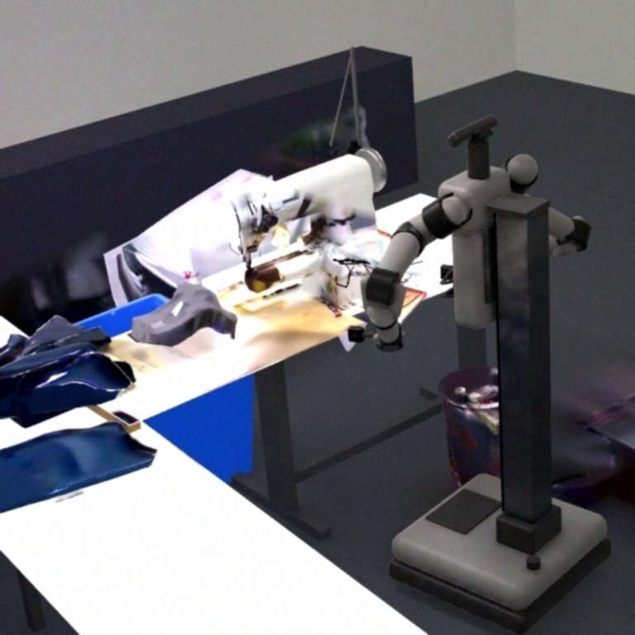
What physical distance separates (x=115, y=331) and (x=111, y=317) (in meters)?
0.06

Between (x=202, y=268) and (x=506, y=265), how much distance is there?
173.4cm

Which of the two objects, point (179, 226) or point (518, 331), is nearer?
point (518, 331)

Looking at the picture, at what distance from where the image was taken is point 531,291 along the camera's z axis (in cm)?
365.1

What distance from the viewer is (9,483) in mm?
3433

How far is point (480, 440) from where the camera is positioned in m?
4.45

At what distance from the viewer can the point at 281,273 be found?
4070 mm

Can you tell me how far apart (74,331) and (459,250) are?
1152mm

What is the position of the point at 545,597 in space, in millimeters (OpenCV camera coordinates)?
(641, 787, 3926)

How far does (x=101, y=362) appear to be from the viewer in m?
3.76

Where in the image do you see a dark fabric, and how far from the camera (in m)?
(154, 329), 3.887 m

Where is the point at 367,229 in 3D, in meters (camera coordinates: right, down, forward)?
(0.149, -0.263, 4.165)

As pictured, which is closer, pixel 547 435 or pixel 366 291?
pixel 366 291

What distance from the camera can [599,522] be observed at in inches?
161.30

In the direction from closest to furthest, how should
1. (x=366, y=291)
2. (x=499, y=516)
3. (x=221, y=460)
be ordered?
(x=366, y=291) → (x=499, y=516) → (x=221, y=460)

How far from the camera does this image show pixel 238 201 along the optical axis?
3.90m

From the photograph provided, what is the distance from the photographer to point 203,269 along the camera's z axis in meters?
5.13

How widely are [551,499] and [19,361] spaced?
1546 mm
